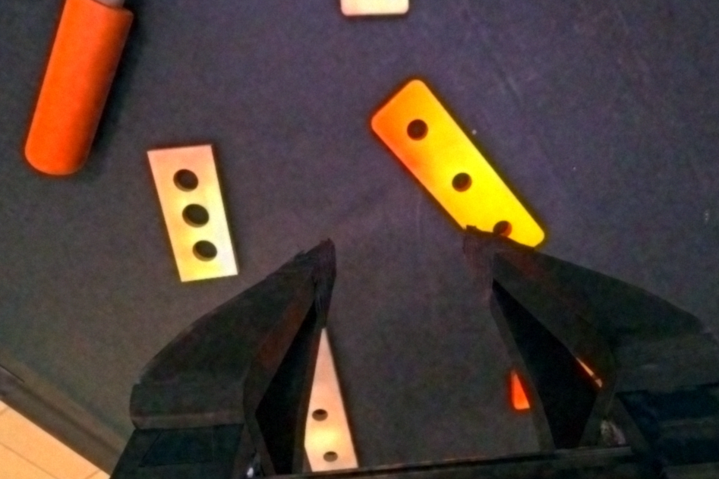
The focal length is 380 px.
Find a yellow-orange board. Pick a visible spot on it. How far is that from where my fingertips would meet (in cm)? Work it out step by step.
Where the fingertips would meet: pixel (398, 245), depth ≈ 14.4 cm
Yellow-orange board: pixel (489, 200), depth ≈ 19.5 cm
Ahead = object depth − fingertip depth = 19.5 − 14.4 = 5.1 cm
Right of the fingertips ≈ 4.9 cm
Down from the fingertips ≈ -1.5 cm
Distance = √(ahead² + right² + down²) = √(5.1² + 4.9² + (-1.5)²) = 7.2 cm
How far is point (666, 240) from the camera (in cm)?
21.8
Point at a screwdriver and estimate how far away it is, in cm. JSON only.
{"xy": [91, 42], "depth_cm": 14.7}
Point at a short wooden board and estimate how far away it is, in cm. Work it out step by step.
Position in the image: (219, 222)
Opposite edges: (180, 147), (207, 278)
Apparent size = √((207 − 180)² + (278 − 147)²) = 134 px
Actual size ≈ 7.0 cm
Distance = focal length × actual size / apparent size = 380 × 7.0 / 134 = 19.9 cm
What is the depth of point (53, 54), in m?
0.148
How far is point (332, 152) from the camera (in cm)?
18.8
